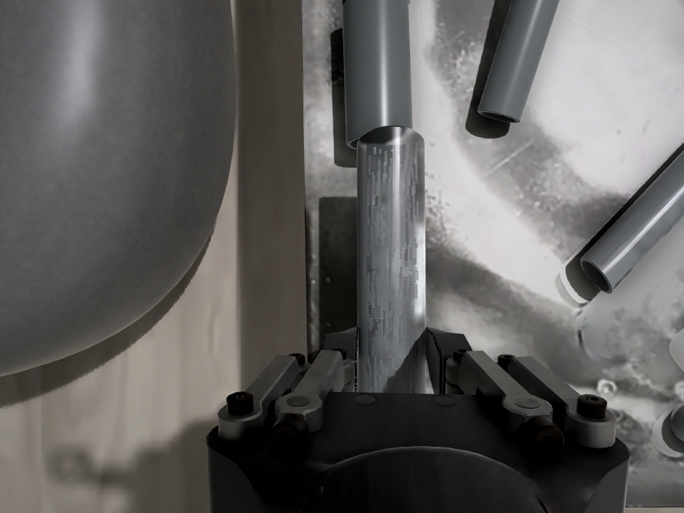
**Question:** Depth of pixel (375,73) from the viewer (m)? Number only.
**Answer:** 0.255

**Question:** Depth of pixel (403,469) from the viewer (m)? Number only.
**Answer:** 0.089

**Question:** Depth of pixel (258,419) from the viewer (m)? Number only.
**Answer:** 0.121

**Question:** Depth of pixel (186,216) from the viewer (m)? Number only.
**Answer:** 0.396

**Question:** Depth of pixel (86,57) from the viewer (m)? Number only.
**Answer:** 0.304

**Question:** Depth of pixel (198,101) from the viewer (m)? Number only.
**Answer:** 0.375

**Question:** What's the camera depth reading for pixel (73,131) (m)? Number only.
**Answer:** 0.303

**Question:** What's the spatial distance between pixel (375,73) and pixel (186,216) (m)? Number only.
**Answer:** 0.198

